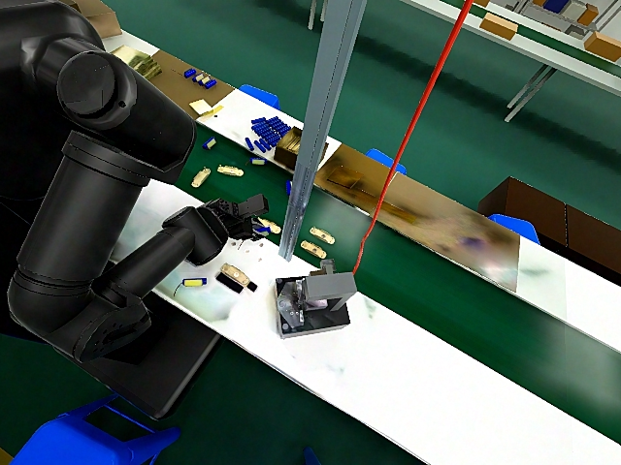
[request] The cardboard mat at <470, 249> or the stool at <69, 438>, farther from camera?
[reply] the cardboard mat
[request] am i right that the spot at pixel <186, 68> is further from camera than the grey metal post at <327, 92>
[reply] yes
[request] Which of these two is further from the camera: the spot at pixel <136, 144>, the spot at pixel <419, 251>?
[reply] the spot at pixel <419, 251>
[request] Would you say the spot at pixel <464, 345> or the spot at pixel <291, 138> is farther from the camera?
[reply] the spot at pixel <291, 138>
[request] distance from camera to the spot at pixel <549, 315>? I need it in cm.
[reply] 99.6 centimeters
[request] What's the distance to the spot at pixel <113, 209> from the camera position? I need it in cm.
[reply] 32.7 centimeters
